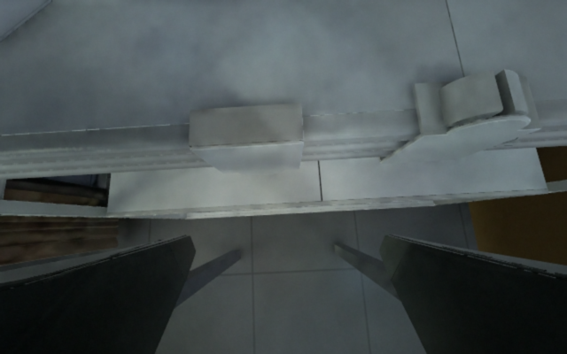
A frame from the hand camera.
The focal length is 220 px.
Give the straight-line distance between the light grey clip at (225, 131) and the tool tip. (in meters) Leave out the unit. 0.061
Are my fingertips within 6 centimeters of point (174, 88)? No.
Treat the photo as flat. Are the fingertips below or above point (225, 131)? Below.
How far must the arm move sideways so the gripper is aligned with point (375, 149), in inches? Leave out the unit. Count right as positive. 2.3
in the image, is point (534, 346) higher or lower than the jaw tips Lower.
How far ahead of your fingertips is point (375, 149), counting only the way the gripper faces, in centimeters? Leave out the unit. 6.4
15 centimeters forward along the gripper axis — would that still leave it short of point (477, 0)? No.
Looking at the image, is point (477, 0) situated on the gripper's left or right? right
